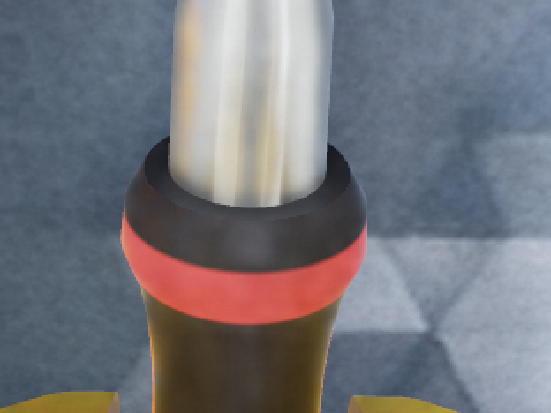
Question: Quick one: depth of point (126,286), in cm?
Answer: 12.3 centimetres

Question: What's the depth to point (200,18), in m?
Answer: 0.062 metres

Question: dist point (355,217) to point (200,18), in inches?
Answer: 0.6 inches

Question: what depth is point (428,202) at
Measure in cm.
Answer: 11.9 centimetres

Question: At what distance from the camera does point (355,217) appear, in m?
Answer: 0.069 metres

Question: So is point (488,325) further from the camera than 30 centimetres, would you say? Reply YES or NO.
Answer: NO

